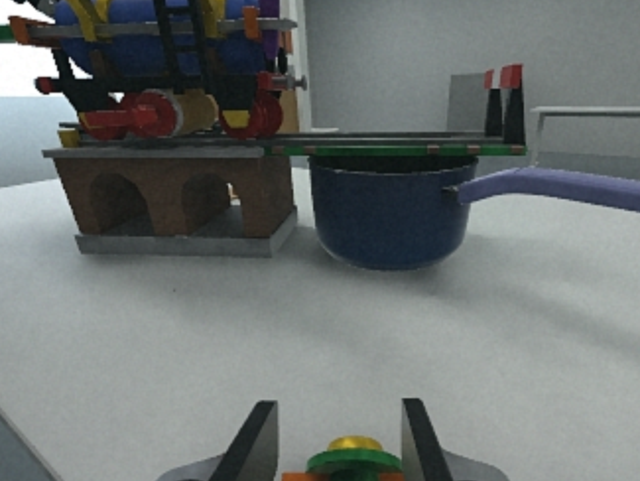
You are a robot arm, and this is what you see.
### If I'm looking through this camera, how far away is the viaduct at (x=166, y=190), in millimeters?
I'd say 350 mm.

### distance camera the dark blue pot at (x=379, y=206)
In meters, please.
That's 0.275 m.

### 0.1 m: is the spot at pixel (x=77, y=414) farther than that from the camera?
yes

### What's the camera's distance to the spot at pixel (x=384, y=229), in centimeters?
The depth is 28.2 cm.

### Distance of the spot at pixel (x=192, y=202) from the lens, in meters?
0.371 m, roughly.

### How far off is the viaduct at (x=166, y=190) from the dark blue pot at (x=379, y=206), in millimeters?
Estimated: 211 mm.

